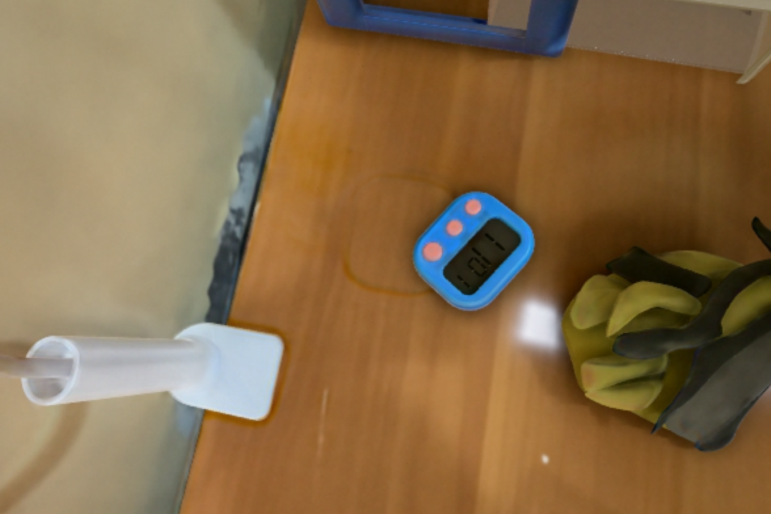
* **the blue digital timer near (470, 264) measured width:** 69 mm.
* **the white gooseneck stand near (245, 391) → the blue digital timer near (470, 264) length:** 168 mm.
